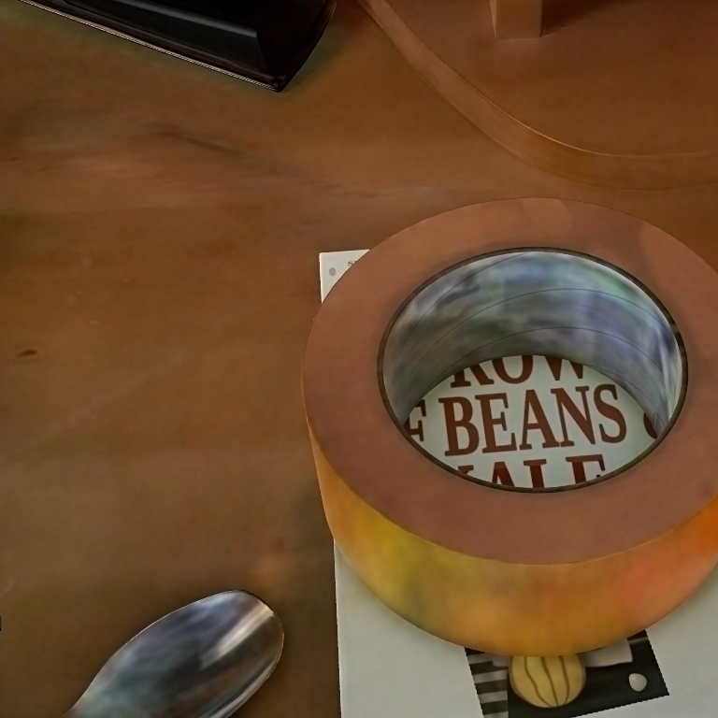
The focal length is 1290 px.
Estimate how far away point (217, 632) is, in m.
0.37
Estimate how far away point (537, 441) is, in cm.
36.8
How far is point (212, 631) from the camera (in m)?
0.37
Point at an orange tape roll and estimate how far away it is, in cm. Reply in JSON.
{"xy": [509, 583], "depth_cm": 29.9}
